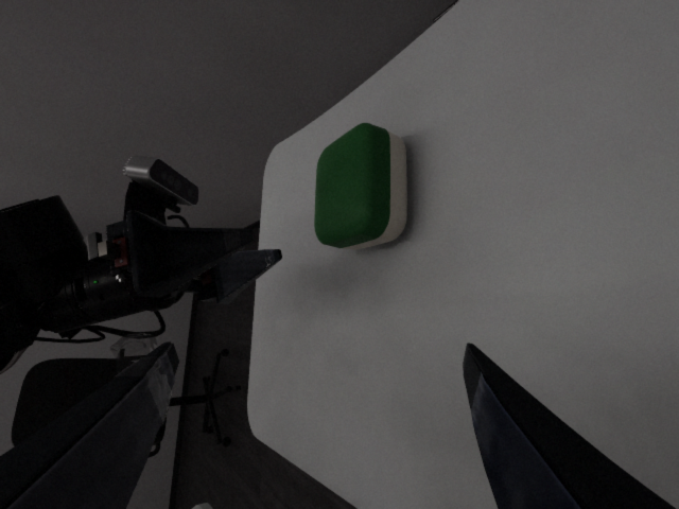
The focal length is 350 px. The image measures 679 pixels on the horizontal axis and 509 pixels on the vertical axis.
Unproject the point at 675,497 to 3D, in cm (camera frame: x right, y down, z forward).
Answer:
(14.9, 10.8, 15.6)

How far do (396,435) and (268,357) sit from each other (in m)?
0.266

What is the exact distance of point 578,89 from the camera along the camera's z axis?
0.695ft

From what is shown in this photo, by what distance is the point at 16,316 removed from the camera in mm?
276

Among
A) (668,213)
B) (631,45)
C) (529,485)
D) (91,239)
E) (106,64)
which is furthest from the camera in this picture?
(106,64)

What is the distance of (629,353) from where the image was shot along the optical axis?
0.175 metres

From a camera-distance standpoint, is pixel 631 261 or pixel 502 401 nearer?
pixel 502 401

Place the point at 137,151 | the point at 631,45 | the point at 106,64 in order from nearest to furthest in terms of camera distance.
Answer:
the point at 631,45, the point at 106,64, the point at 137,151

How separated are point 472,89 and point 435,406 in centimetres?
24.8

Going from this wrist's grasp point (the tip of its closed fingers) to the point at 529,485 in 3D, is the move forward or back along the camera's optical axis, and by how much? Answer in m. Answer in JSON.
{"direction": "back", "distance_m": 0.038}

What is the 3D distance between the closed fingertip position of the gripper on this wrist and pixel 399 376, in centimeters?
21.2

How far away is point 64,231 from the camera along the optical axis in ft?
0.956

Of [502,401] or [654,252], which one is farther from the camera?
[654,252]

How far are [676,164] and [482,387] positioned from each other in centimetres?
16.9

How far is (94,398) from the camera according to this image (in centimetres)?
8.3

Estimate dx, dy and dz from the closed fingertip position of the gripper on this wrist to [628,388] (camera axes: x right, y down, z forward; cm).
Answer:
(14.9, 3.4, 6.6)

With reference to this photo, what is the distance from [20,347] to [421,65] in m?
0.420

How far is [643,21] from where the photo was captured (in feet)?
0.622

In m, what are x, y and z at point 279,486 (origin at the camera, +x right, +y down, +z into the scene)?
(-0.297, 1.147, 1.737)

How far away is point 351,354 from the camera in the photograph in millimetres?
356

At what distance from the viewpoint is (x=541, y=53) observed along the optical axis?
23.4 centimetres

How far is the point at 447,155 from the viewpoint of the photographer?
28.9 centimetres

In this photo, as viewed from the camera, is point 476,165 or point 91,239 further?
point 476,165

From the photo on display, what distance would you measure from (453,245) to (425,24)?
2.187 ft

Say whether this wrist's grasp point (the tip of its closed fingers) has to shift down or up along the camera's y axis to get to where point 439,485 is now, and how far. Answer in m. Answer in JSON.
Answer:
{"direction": "down", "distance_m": 0.134}

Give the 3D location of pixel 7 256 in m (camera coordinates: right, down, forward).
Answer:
(-0.258, 0.001, 0.273)

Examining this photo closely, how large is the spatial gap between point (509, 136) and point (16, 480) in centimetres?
28.2
